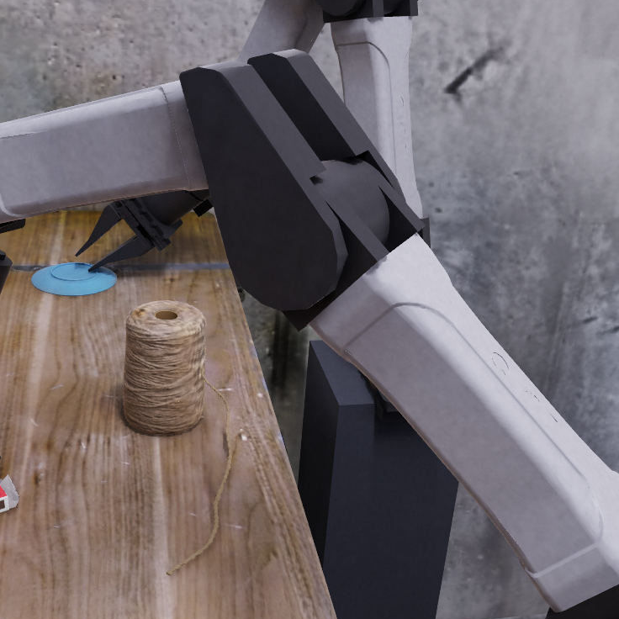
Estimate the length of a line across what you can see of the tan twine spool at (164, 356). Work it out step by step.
Actual size ≈ 11.8 cm
Edge pixels: (162, 434), (166, 300)
Size in the image = sqrt((166 - 162)^2 + (434 - 300)^2) = 134 px
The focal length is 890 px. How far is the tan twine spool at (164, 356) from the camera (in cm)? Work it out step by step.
Distance from the camera = focal length * actual size / size in the image = 890 * 11.8 / 134 = 78.4 cm
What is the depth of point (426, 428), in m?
0.46
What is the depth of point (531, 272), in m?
1.52
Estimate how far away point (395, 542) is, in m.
0.96
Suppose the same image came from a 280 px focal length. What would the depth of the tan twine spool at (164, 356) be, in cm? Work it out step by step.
Distance from the camera = focal length * actual size / size in the image = 280 * 11.8 / 134 = 24.7 cm
